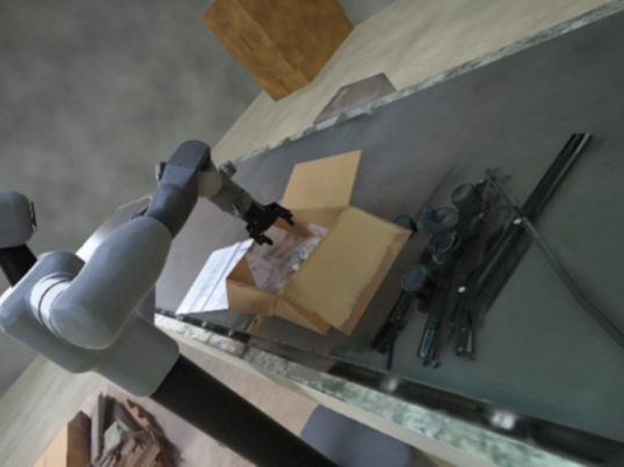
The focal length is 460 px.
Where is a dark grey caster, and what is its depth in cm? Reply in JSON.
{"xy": [470, 201], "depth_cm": 81.2}
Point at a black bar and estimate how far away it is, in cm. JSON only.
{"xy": [489, 267], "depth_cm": 72.3}
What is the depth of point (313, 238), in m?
1.201
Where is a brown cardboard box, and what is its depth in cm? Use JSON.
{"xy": [349, 282], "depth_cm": 84.9}
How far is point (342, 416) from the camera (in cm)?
155.7
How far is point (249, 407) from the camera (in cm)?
124.1
